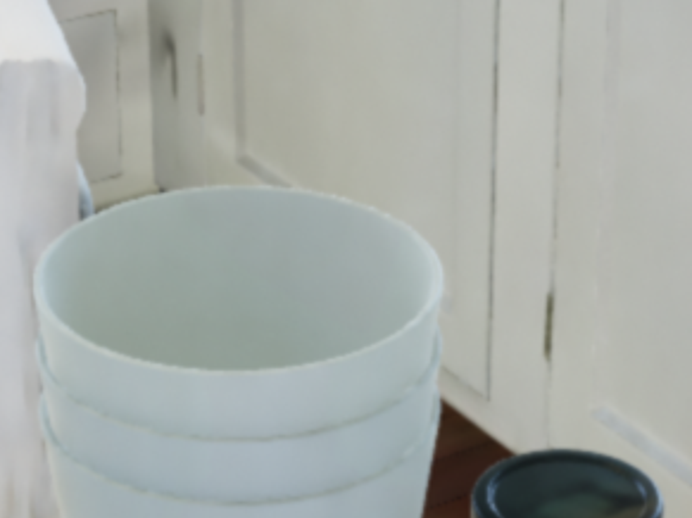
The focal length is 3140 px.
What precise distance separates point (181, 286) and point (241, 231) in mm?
19

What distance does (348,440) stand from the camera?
668mm

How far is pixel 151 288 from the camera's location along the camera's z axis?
731 mm

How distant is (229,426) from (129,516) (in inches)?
1.36

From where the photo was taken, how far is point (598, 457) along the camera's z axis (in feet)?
2.399

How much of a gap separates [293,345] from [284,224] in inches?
1.18

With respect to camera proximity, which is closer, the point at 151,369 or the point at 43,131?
the point at 151,369

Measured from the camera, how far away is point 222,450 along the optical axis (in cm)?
66.0

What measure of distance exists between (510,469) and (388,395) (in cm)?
6.4

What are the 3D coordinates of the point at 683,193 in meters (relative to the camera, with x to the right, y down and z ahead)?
(0.244, -0.047, 2.266)

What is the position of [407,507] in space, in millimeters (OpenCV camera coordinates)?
(14, 55, 694)

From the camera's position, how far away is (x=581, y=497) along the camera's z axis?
2.354 ft

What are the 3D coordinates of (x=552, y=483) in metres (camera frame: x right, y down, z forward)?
(0.048, 0.052, 0.723)

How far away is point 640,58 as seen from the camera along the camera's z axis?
2270 millimetres

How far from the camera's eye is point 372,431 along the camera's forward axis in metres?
0.671

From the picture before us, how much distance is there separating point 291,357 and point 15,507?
0.345ft

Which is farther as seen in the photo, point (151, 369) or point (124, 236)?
point (124, 236)

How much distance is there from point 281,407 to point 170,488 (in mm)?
32

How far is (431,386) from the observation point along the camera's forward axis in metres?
0.689

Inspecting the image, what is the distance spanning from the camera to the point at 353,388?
663 millimetres
